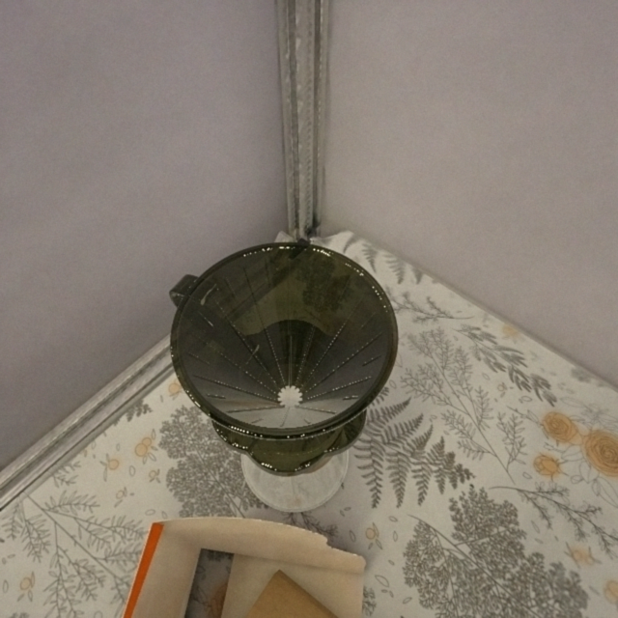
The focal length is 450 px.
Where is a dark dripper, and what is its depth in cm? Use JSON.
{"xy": [331, 338], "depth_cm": 25.5}
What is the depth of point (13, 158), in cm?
27.9
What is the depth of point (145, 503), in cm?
36.6
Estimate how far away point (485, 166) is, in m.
0.363
